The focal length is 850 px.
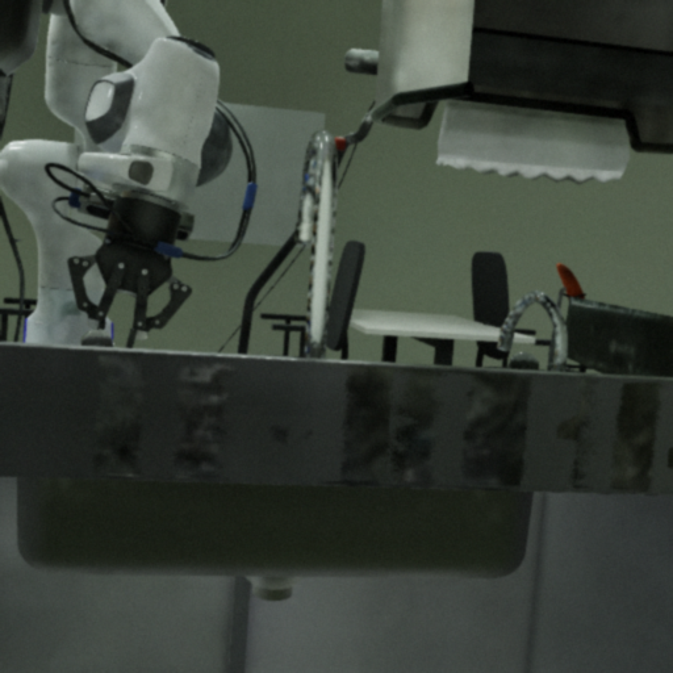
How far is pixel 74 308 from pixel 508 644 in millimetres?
909

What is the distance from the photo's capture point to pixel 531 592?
1373 millimetres

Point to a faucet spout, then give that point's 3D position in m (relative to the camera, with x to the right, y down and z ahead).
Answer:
(308, 229), at (-0.029, -0.109, 0.859)

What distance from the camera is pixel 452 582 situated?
134.9 cm

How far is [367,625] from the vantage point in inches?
52.49

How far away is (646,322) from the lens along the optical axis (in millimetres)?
915

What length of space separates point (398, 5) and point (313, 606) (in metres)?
0.917

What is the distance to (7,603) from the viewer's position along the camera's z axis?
48.74 inches

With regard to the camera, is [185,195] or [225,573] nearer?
[225,573]

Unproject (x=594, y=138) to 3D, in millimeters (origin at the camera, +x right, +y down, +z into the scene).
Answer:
(260, -199, 852)

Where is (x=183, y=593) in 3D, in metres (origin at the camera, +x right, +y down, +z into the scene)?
(-0.232, 0.389, 1.279)

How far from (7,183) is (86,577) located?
0.648 m

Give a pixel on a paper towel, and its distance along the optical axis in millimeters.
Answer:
(529, 143), 838 millimeters

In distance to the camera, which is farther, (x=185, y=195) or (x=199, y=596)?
(x=199, y=596)

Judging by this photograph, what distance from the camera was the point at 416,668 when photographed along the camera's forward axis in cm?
135.5

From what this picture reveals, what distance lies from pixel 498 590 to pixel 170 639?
52.3 cm

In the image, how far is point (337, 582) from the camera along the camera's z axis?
4.322ft

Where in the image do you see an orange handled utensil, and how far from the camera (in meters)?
(575, 291), 1.162 meters

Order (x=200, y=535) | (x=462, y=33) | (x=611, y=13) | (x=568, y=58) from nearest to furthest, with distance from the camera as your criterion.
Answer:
1. (x=462, y=33)
2. (x=568, y=58)
3. (x=200, y=535)
4. (x=611, y=13)

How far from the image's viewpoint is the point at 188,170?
3.013ft
